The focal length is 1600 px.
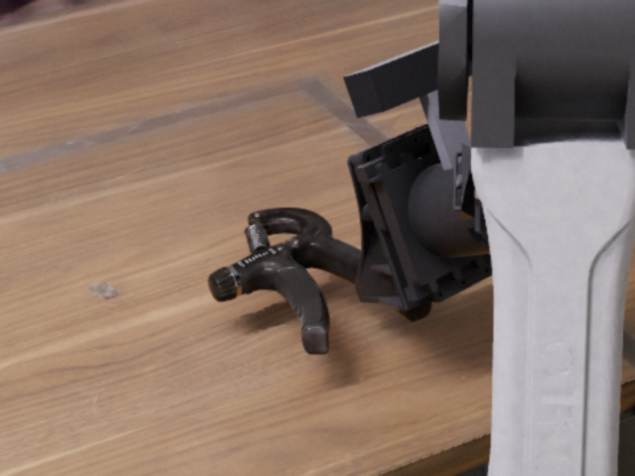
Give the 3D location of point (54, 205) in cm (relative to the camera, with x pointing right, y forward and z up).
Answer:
(-20.0, 122.1, 2.5)

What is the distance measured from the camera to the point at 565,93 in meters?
0.553

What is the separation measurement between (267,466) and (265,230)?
0.199 metres

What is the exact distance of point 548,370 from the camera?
57.9 centimetres

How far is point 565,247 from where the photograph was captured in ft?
1.856

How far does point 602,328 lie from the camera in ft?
1.884

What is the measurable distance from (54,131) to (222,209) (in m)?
0.199

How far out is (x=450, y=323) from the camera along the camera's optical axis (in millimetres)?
1067

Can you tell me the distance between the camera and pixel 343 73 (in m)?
1.394

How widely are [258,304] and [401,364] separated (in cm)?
12.0

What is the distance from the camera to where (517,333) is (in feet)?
1.897

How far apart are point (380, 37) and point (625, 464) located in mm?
480

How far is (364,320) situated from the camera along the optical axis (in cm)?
107.4

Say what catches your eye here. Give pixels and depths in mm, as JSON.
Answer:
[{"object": "black hand grip trainer", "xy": [307, 295], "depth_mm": 1006}]

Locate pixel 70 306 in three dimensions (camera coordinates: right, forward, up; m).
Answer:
(-0.170, 1.104, -0.047)

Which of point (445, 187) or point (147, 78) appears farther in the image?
point (147, 78)

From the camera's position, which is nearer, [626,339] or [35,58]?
[626,339]

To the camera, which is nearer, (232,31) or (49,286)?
(49,286)
